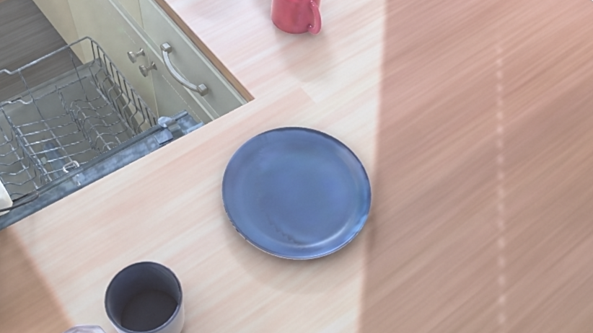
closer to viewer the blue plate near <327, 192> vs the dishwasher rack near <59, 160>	the blue plate
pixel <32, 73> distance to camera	210.1 centimetres
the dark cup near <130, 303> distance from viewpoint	79.6 centimetres
